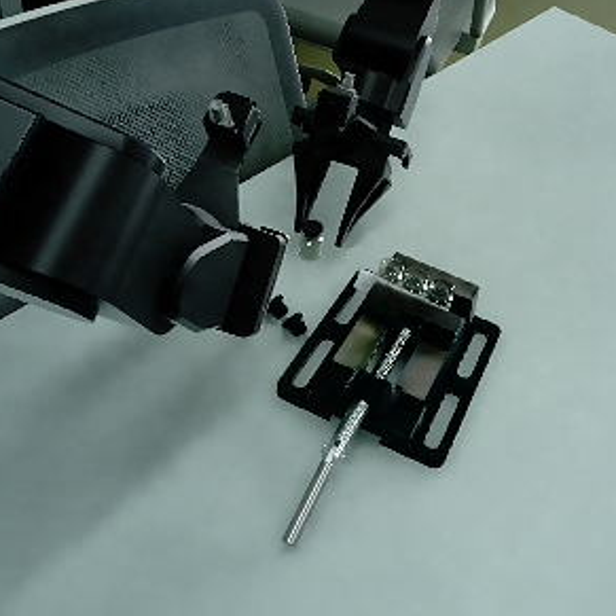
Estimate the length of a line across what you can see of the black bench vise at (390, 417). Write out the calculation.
Physical size: about 13.7 cm
Edge pixels: (284, 371), (452, 445)
Apparent size = sqrt((452 - 284)^2 + (445 - 371)^2) = 184 px
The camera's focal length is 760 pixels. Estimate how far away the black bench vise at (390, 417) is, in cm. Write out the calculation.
Depth = focal length * physical size / apparent size = 760 * 13.7 / 184 = 56.6 cm
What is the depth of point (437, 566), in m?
0.491
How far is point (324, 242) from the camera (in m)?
0.699
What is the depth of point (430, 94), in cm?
93.0
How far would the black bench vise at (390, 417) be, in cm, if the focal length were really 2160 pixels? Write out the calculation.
Depth = focal length * physical size / apparent size = 2160 * 13.7 / 184 = 160.8 cm
